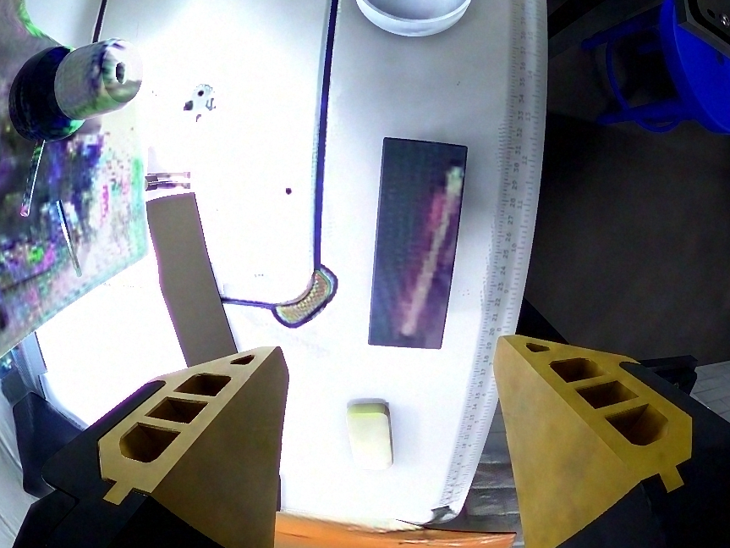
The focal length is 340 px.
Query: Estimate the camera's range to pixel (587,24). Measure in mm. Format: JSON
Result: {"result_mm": 295}
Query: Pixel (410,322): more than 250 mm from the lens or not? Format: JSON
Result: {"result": false}
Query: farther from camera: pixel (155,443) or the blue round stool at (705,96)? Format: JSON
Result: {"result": "blue round stool at (705,96)"}
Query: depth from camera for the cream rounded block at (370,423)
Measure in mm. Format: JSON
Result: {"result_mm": 212}
